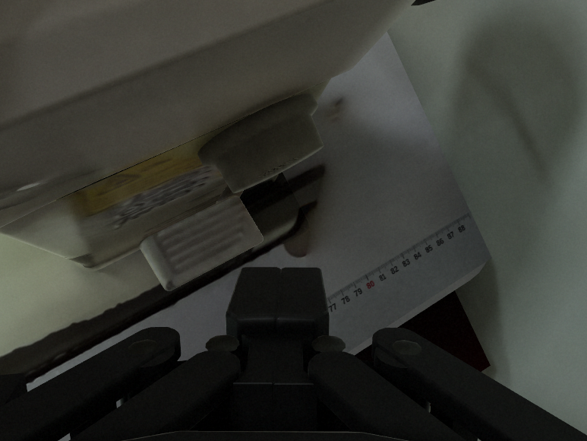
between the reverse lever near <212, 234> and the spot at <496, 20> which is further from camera spot at <496, 20>
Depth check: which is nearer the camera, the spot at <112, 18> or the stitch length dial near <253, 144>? spot at <112, 18>
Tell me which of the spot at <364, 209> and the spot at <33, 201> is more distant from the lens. spot at <364, 209>
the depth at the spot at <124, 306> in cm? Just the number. 27.8
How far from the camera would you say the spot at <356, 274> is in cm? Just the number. 31.6
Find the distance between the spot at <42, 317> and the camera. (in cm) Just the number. 26.7
